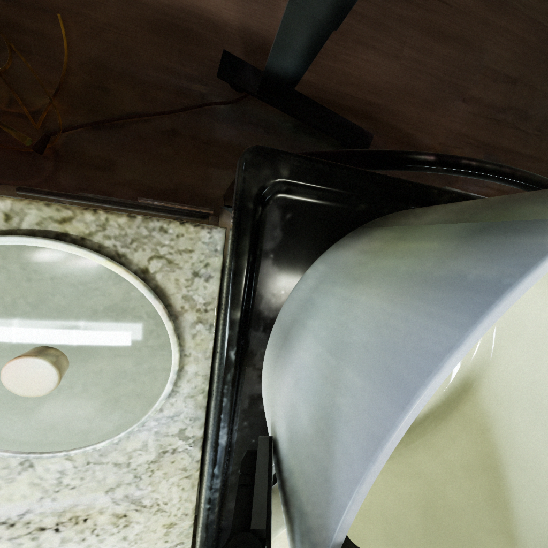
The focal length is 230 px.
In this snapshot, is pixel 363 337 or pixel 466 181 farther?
pixel 466 181

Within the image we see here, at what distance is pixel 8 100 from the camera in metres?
0.78

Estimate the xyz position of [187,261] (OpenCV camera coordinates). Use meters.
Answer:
(-0.091, -0.013, 0.244)

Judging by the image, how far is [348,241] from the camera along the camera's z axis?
133 millimetres

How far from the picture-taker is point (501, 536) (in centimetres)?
16.3

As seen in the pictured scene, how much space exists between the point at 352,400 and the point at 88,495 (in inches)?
16.77

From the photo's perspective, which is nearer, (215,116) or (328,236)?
(328,236)

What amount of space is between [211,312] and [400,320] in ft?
0.75

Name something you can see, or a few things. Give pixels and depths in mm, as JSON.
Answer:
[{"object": "oven door handle", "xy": [495, 173], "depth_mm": 304}]

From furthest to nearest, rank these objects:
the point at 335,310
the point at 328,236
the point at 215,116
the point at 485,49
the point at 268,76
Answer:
the point at 485,49 → the point at 215,116 → the point at 268,76 → the point at 328,236 → the point at 335,310

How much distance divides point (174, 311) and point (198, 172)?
2.879ft

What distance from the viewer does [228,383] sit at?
0.22 metres

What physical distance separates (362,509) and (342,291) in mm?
186

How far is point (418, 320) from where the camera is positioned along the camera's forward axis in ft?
0.20

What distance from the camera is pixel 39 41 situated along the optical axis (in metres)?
0.76

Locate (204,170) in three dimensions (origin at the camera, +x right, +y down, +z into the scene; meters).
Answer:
(-0.291, -0.430, 0.975)

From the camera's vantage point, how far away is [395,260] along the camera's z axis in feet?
0.29

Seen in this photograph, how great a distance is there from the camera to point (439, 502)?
184 millimetres
